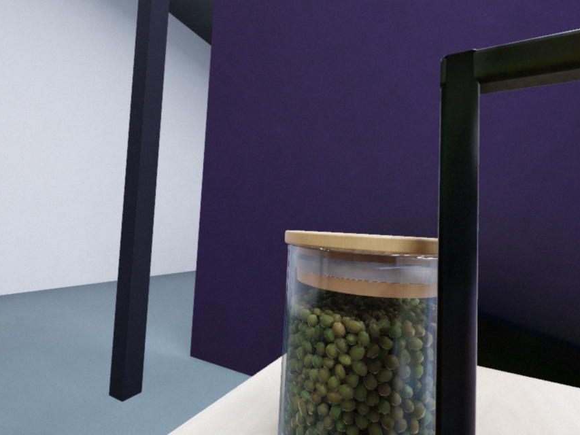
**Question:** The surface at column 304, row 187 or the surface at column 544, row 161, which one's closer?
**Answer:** the surface at column 544, row 161

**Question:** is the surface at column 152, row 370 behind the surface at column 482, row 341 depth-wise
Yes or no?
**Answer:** yes

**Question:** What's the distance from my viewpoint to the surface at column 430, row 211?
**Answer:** 1057 millimeters

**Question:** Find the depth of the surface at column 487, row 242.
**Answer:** 974 millimeters

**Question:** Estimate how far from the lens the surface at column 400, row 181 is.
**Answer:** 1111 millimeters

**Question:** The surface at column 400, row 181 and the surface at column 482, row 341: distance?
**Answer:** 574 millimeters

